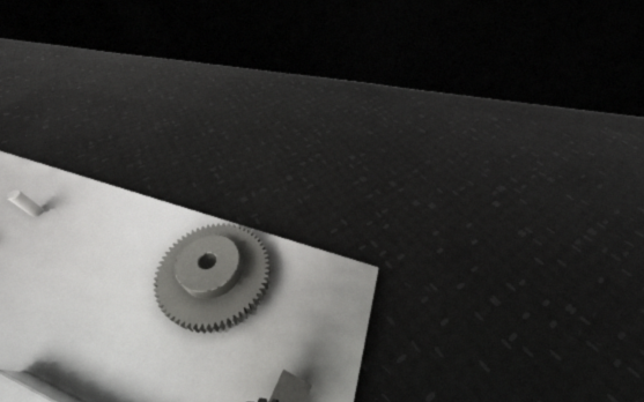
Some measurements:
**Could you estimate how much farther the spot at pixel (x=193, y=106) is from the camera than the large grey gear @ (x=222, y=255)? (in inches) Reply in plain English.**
Around 5.2 inches, I think.

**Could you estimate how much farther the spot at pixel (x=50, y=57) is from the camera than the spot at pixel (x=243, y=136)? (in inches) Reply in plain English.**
Around 2.8 inches, I think.

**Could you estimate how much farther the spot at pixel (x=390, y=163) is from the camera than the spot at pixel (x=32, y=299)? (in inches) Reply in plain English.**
Around 4.2 inches, I think.

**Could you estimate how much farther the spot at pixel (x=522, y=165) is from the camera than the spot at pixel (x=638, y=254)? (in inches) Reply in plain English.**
Around 2.0 inches, I think.

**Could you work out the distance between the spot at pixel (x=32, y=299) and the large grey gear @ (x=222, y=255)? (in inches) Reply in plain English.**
Around 4.4 inches.

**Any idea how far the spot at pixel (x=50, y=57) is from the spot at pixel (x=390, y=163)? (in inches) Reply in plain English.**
Roughly 17.5 inches in a straight line.

